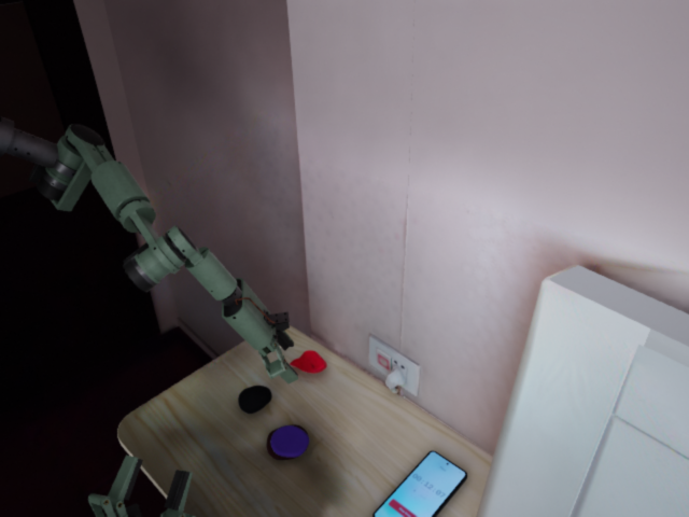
distance from camera to the spot at pixel 576,315	630 mm
the black-framed smartphone located at 434,486 / the spot at pixel 576,315 distance	439 mm
the white wall socket located at 408,367 camera depth	1045 mm
distant one of the spot at pixel 632,80, the spot at pixel 247,452	The spot at pixel 247,452
the black-framed smartphone located at 434,486 distance to camera	928 mm
